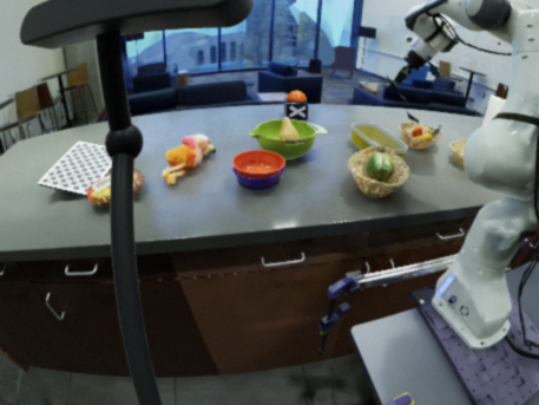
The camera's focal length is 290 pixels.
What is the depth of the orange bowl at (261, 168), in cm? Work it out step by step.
Real span ~ 13.8 cm
Opposite edges: (232, 164), (284, 164)
Span in the image = 284 - 232 = 52 px
Depth = focal length * real span / span in the image = 290 * 13.8 / 52 = 77.0 cm
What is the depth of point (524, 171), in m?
0.341
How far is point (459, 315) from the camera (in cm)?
51.3
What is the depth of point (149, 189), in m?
0.708
